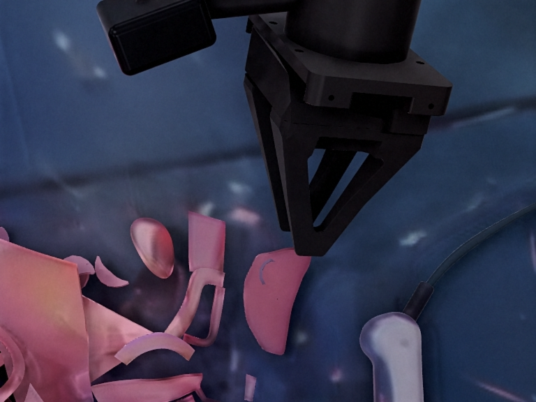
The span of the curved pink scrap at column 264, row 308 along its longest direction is 5 cm.
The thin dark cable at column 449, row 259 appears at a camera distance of 56 cm.
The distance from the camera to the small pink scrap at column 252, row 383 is 56 cm.
